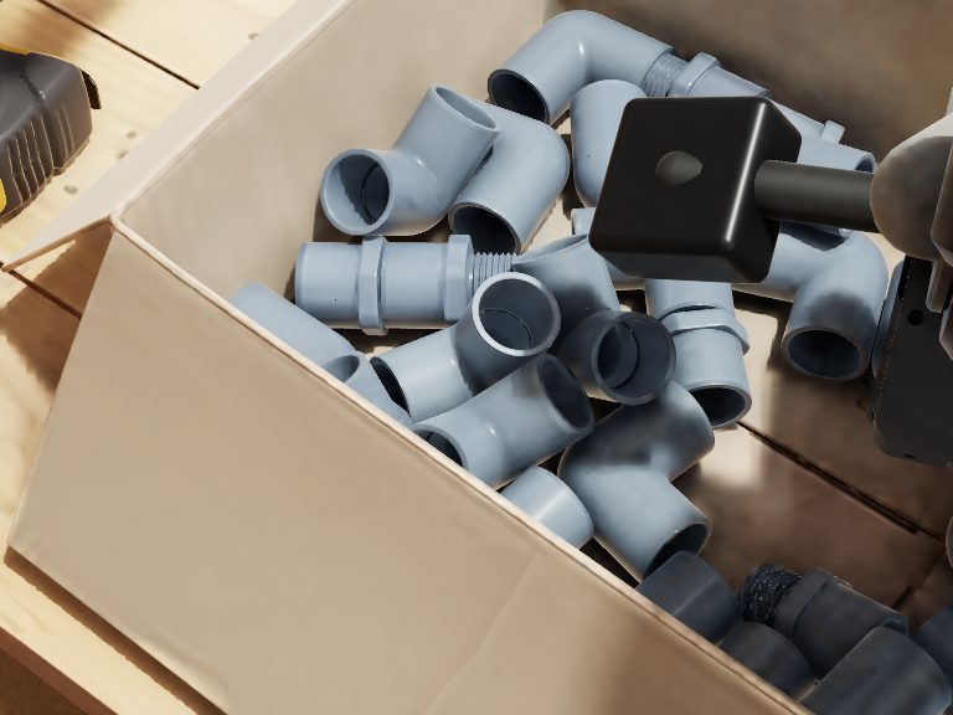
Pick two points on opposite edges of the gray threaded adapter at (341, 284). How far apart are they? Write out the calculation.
Physical span ≈ 2.6 cm
Edges: (341, 242), (341, 327)
Apparent span = 327 - 242 = 85 px
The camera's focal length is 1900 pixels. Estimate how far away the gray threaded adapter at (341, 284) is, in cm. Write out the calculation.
Distance = focal length * physical span / apparent span = 1900 * 2.6 / 85 = 58.1 cm
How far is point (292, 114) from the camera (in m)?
0.541
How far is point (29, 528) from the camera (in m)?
0.534
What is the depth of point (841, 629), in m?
0.489
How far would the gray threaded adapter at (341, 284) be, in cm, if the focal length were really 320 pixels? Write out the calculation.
Distance = focal length * physical span / apparent span = 320 * 2.6 / 85 = 9.8 cm
